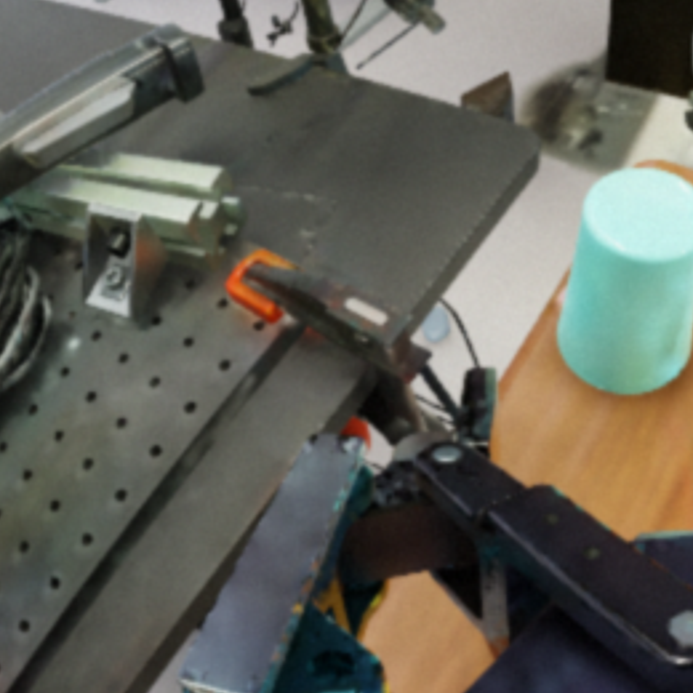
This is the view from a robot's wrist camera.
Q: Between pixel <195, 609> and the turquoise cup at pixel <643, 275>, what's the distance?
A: 0.217 m
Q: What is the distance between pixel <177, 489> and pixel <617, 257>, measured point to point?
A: 0.210 m
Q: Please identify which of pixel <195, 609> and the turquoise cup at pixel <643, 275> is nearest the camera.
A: The turquoise cup at pixel <643, 275>
